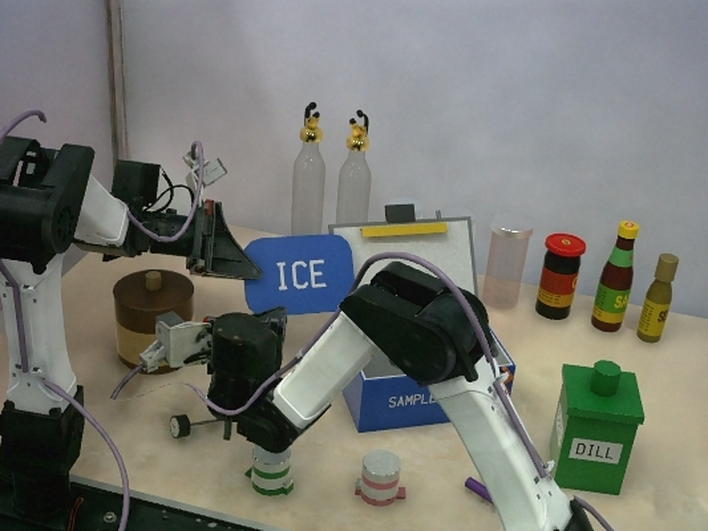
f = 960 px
[INFO] relative depth the clear bottle near <354, 213> wrt the pickle container near <578, 441> (m): 0.4
[INFO] the translucent jar near <508, 263> depth value (m): 1.6
[INFO] the green square lid near <597, 398> camera distance (m): 1.2
[INFO] lens-to-spot at pixel <233, 437> distance (m): 1.3
[INFO] the small bottle near <652, 311> observed depth (m): 1.5
[INFO] depth separation the sauce bottle near <622, 271> to the spot at pixel <118, 150> (m): 0.3
[INFO] the spot at pixel <330, 88> range from camera (m): 1.7
[INFO] the spot at pixel <632, 128> camera distance (m): 1.6
